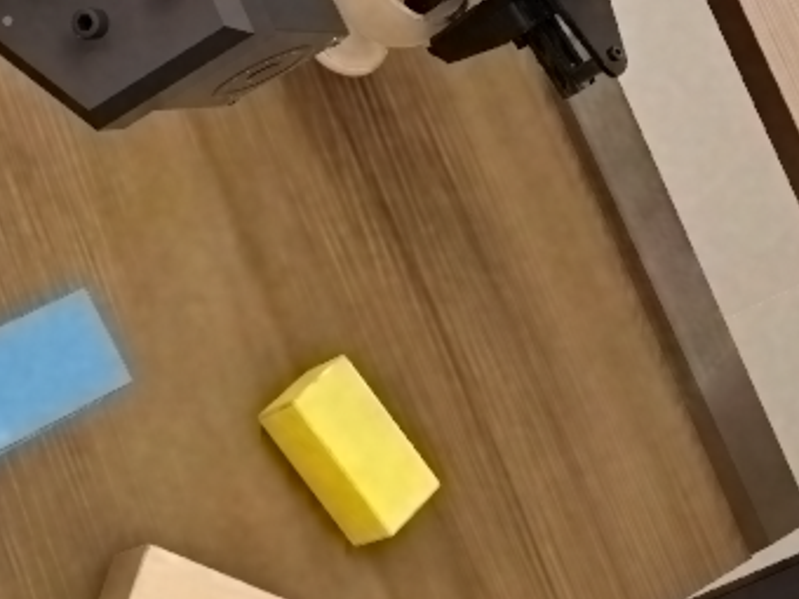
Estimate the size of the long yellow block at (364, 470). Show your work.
Physical size ≈ 6.5 cm
Endpoints: (296, 380), (404, 523)
Apparent size = √((404 − 296)² + (523 − 380)²) = 179 px
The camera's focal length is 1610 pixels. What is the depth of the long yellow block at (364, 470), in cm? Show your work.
Distance from the camera = focal length × physical size ÷ apparent size = 1610 × 6.5 ÷ 179 = 58.5 cm
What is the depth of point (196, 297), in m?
0.594
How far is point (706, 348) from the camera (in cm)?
72.6
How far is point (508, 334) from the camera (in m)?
0.667
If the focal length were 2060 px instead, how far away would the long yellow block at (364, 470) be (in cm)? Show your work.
Distance from the camera = focal length × physical size ÷ apparent size = 2060 × 6.5 ÷ 179 = 74.8 cm
